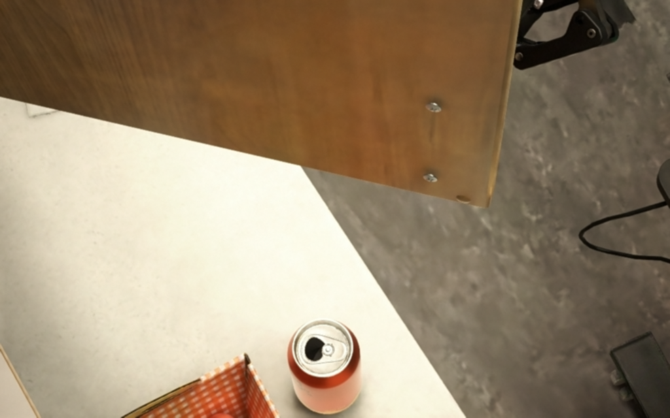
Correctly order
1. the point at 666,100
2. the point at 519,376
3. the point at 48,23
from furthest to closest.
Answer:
the point at 666,100
the point at 519,376
the point at 48,23

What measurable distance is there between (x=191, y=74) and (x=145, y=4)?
0.079 metres

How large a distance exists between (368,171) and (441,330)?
4.660 ft

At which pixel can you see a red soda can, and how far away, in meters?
(317,377), 1.329 meters

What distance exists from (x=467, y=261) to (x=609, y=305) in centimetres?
23.3

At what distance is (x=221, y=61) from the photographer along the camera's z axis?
87.5 centimetres

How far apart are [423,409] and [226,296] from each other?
223mm

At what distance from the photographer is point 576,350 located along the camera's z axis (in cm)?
234.4

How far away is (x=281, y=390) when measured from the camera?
1.445 meters

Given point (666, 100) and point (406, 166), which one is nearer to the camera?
point (406, 166)

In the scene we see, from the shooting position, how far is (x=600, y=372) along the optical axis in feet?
7.643

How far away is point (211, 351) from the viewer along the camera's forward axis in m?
1.463

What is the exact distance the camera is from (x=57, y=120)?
1.563 m

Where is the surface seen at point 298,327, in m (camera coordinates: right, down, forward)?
(-0.036, 0.116, 1.469)

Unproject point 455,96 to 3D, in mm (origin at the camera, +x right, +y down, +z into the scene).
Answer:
(67, -62, 838)

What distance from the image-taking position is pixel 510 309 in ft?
7.787

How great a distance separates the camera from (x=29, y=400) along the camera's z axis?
36.44 inches

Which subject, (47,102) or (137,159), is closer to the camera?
(47,102)
